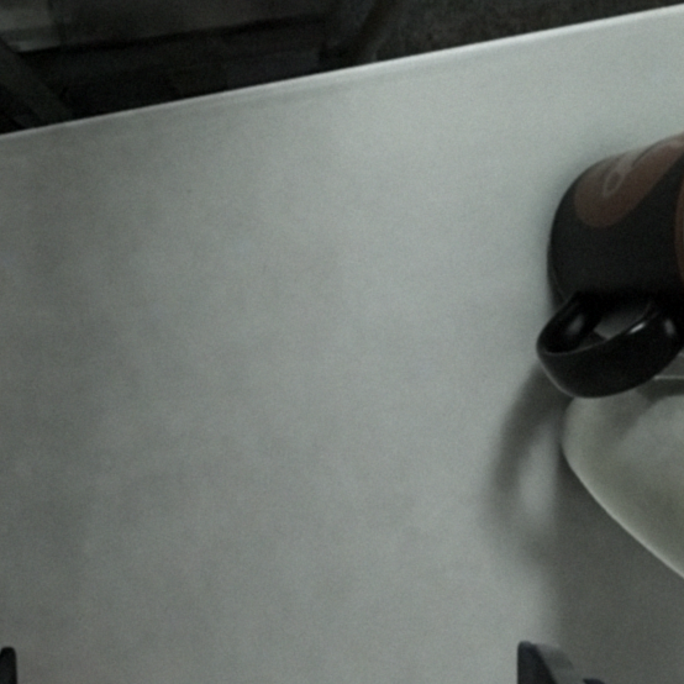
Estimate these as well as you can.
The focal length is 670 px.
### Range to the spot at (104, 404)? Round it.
About 0.27 metres.

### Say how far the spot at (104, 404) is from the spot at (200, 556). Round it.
About 0.07 metres.

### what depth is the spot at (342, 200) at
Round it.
About 0.28 metres.

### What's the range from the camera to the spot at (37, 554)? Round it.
About 0.27 metres.

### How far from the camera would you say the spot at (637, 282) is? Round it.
About 0.24 metres.

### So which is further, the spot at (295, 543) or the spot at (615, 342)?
The spot at (295, 543).

